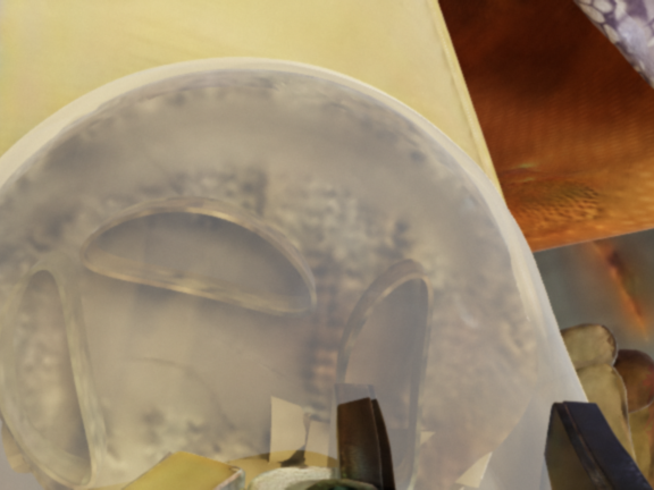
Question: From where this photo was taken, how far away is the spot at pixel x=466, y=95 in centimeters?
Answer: 35.9 cm

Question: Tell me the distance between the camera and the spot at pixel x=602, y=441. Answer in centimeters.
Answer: 15.2 cm

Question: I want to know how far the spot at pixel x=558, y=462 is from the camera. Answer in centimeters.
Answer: 16.1 cm

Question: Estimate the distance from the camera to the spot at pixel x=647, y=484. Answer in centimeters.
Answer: 13.9 cm

